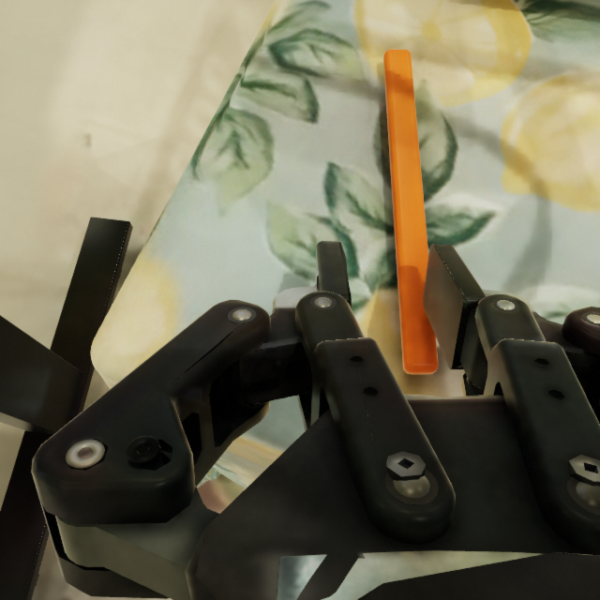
(1) Based on this photo, what's the distance between the orange strip seen at <412, 263> and point <319, 33>?
Solution: 12.0 centimeters
(2) How much is the distance from point <116, 465> to point <485, 534>?
Solution: 5.3 centimeters
(3) Who's farther from the camera here, point <116, 465> or point <319, 33>?
Solution: point <319, 33>
